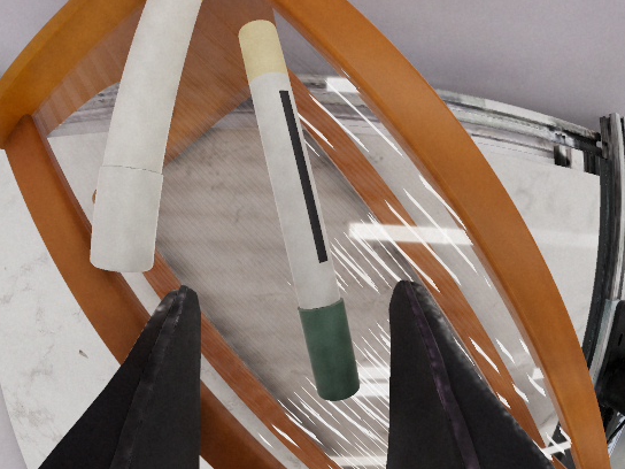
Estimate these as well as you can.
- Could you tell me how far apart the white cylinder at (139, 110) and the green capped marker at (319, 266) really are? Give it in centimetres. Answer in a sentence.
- The estimated distance from the green capped marker at (319, 266) to the white cylinder at (139, 110) is 6.8 cm.
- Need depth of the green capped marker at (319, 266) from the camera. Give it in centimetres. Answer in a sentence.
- The camera sees the green capped marker at (319, 266) at a depth of 8.8 cm.
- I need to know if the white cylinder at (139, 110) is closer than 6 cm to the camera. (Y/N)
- N
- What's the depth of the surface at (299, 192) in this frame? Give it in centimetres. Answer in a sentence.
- The surface at (299, 192) is at a depth of 8.7 cm.
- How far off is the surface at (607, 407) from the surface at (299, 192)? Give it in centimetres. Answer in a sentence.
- The segment joining the surface at (299, 192) and the surface at (607, 407) has a length of 45.2 cm.
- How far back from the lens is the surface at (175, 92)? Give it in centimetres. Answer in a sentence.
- The scene depth at the surface at (175, 92) is 9.0 cm.
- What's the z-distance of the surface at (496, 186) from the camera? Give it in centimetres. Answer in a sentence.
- Looking through the camera, the surface at (496, 186) is about 9.6 cm away.
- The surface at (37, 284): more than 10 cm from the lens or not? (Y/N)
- Y
